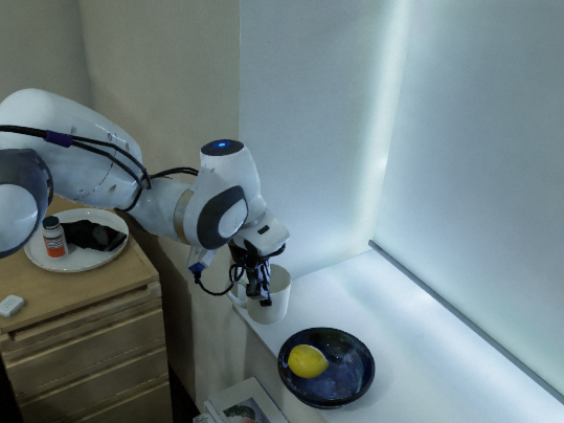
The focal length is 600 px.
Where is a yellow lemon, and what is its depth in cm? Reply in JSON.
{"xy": [309, 368], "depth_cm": 112.5}
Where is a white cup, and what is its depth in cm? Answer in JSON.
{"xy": [279, 281], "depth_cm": 122.5}
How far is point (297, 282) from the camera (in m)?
1.42
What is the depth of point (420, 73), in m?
1.19
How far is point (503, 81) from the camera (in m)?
1.03
